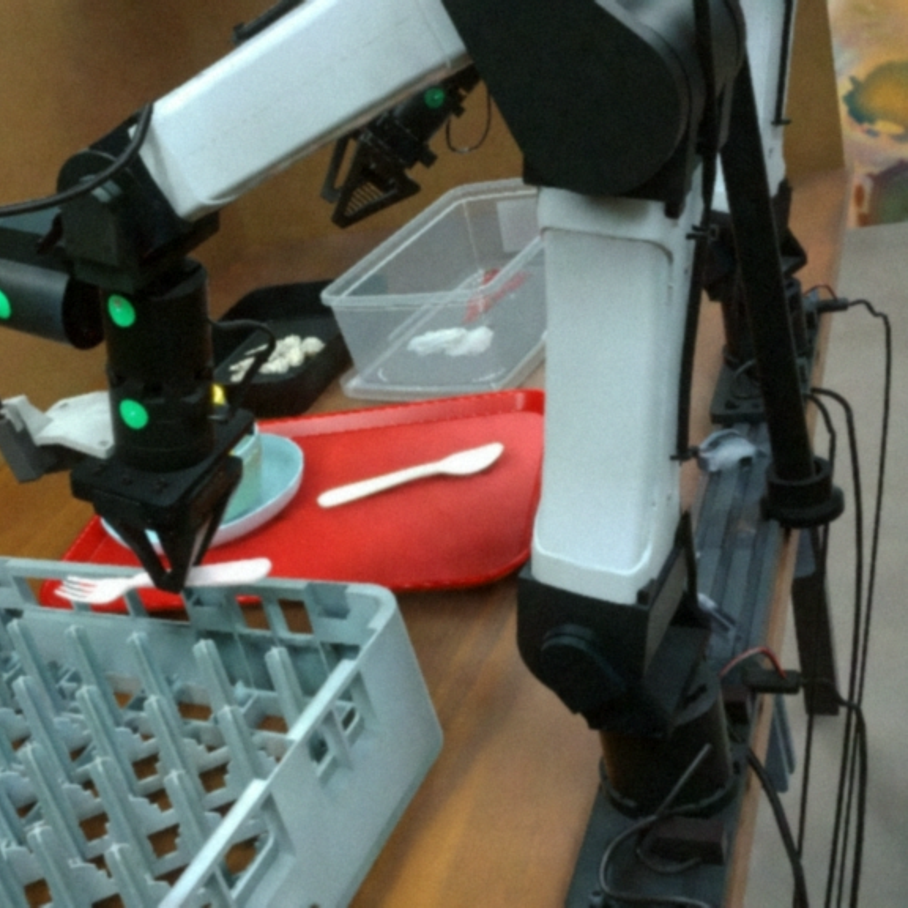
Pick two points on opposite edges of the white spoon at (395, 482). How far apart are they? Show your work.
Physical size ≈ 15.7 cm
Edges: (318, 504), (501, 453)
Apparent size = √((501 - 318)² + (504 - 453)²) = 190 px
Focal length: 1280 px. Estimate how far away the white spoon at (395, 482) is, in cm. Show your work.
Distance = focal length · physical size / apparent size = 1280 · 15.7 / 190 = 105.8 cm
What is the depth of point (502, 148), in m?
1.627
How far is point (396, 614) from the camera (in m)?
0.734
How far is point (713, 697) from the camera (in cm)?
61.6
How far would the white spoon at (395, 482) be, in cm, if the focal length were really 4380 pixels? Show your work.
Distance = focal length · physical size / apparent size = 4380 · 15.7 / 190 = 361.9 cm
